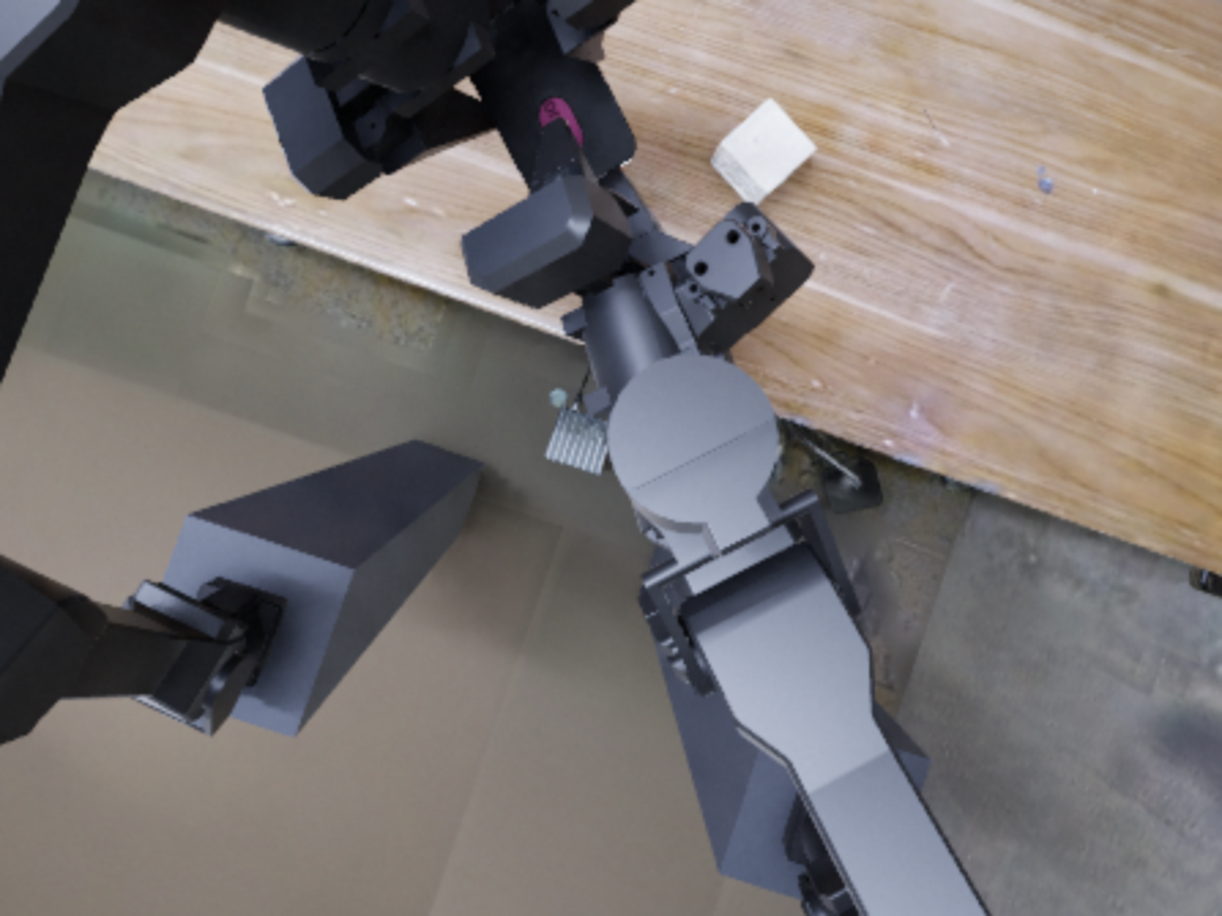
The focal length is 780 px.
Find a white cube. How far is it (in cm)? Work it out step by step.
Location: (753, 170)
Opposite edges: (729, 182), (794, 123)
Span in pixels = sqrt((794 - 729)^2 + (182 - 123)^2) = 88 px
True span: about 7.0 cm
Distance = focal length * true span / span in pixels = 780 * 7.0 / 88 = 62.0 cm
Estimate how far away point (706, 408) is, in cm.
26.3
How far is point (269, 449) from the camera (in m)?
1.476
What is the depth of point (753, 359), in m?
0.651
